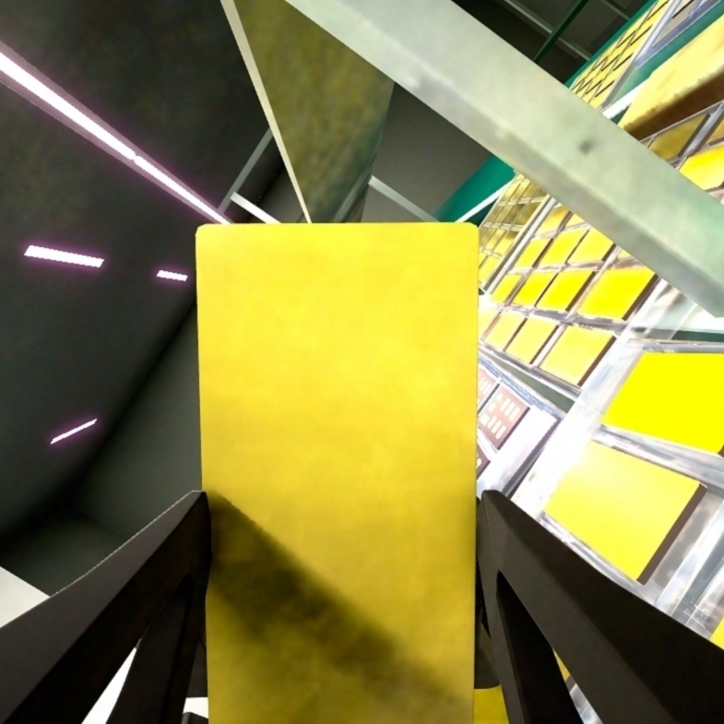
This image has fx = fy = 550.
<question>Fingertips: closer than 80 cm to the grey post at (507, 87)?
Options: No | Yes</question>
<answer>Yes</answer>
